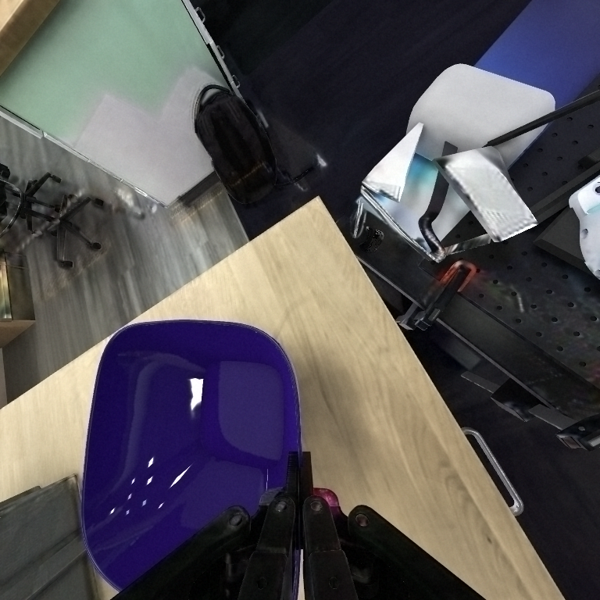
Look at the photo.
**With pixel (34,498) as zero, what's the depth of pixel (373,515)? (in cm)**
-19.4 cm.

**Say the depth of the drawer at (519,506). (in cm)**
25.3 cm.

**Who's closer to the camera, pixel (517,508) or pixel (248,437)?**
Pixel (248,437).

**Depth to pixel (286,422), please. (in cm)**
19.4 cm.

